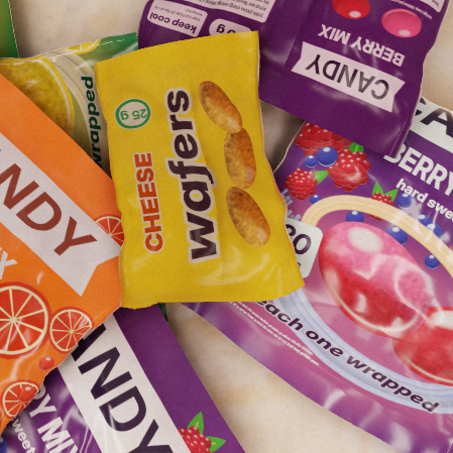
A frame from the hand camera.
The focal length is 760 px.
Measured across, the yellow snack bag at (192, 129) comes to 63 millimetres.
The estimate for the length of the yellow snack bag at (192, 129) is 111 millimetres.
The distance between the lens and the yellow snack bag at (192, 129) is 305 millimetres.
